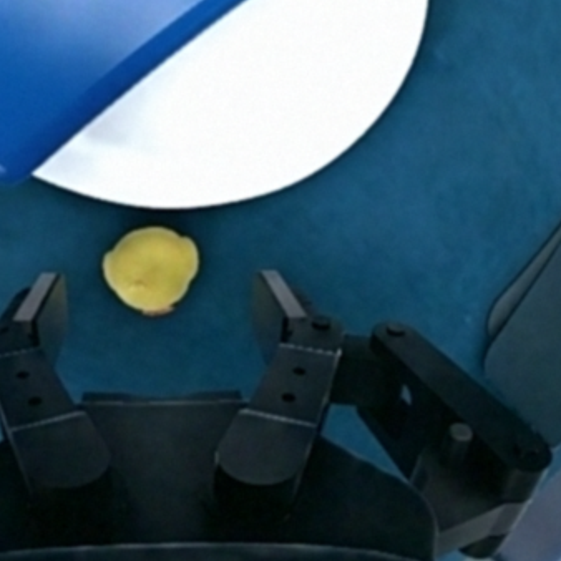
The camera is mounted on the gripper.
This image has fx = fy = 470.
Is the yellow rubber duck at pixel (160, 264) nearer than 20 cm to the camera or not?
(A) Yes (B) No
A

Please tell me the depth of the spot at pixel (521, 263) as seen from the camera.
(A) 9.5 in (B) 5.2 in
A

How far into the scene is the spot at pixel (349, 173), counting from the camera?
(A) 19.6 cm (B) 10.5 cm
A

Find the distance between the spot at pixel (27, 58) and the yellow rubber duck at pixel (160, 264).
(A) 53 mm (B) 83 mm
B

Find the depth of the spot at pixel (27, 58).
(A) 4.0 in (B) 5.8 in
A

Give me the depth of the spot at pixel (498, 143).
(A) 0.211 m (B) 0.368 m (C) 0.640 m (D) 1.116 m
A

